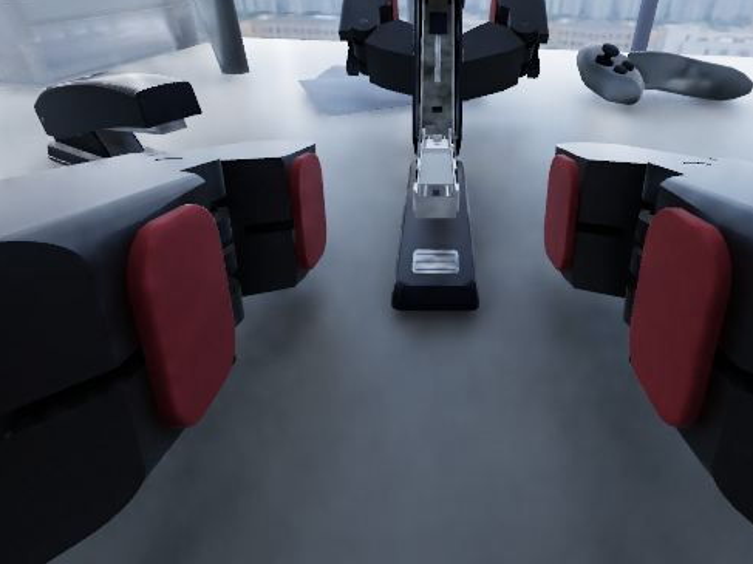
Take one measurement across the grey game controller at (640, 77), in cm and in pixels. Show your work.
Actual span ~ 14.6 cm
Endpoints: (578, 68), (749, 93)
Span in pixels = sqrt((749 - 578)**2 + (93 - 68)**2) = 173 px
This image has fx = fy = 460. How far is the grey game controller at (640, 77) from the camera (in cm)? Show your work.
Distance = focal length * actual span / span in pixels = 460 * 14.6 / 173 = 38.8 cm
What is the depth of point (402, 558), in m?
0.097
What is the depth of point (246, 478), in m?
0.111
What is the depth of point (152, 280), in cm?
6.4
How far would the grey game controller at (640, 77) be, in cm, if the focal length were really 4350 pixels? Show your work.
Distance = focal length * actual span / span in pixels = 4350 * 14.6 / 173 = 367.1 cm
